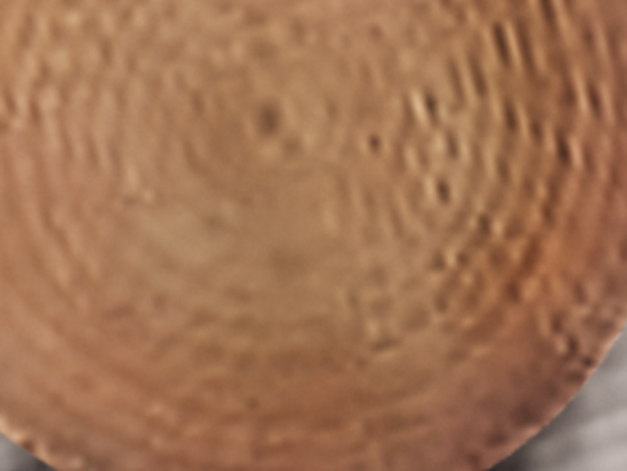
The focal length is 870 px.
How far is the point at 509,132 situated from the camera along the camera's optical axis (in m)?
0.165

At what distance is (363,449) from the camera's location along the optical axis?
0.174 metres

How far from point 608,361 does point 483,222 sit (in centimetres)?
4.0

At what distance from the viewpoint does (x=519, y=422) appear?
17.4 cm

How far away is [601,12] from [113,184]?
9.7cm

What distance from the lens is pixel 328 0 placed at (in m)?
0.160

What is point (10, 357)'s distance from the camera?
0.170 meters

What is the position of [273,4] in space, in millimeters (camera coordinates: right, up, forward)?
(-7, 43, 160)

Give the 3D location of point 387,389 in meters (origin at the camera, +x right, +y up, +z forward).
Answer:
(0.014, -0.029, 0.173)

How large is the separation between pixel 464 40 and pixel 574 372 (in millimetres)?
67

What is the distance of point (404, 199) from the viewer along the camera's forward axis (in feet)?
0.547

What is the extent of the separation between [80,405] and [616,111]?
0.382ft

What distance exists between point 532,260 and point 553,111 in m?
0.029

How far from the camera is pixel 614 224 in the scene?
0.553 ft

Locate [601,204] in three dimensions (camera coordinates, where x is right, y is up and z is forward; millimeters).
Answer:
(55, 6, 168)

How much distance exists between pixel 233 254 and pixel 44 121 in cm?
4.4

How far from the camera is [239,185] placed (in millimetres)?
166

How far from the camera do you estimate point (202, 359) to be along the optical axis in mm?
171
